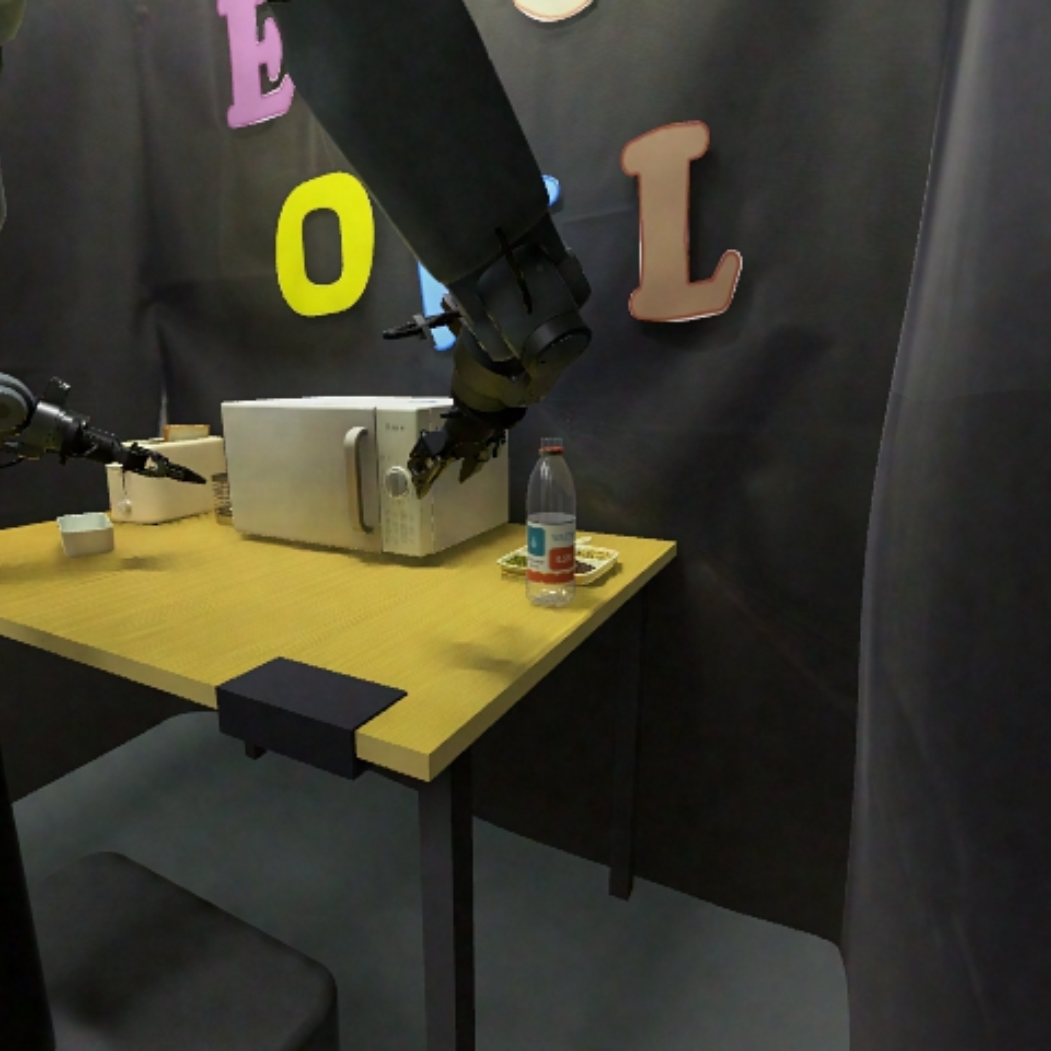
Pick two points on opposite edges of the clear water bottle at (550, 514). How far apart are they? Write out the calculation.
Physical span ~ 21.7 cm
Edge pixels: (550, 437), (550, 603)
Apparent span = 603 - 437 = 166 px
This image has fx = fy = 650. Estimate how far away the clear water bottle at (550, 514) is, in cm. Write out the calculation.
Distance from the camera = focal length * physical span / apparent span = 650 * 21.7 / 166 = 85.0 cm
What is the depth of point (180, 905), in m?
0.996
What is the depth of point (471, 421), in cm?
62.5
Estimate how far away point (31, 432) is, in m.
0.946
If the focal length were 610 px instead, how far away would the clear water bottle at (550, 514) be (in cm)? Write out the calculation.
Distance from the camera = focal length * physical span / apparent span = 610 * 21.7 / 166 = 79.7 cm
